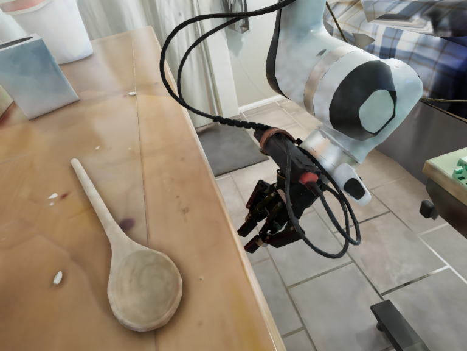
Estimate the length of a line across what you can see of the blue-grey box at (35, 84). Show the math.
Real size: about 17.4 cm
Edge pixels: (8, 40), (52, 111)
Size in the image = sqrt((52 - 8)^2 + (111 - 40)^2) = 84 px
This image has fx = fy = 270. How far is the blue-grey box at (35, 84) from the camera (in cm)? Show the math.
Depth = focal length * real size / size in the image = 270 * 17.4 / 84 = 55.9 cm
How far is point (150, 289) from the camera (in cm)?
22.3
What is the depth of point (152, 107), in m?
0.507
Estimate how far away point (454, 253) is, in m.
1.092
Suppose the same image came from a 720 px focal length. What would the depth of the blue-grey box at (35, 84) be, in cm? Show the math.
Depth = focal length * real size / size in the image = 720 * 17.4 / 84 = 149.1 cm
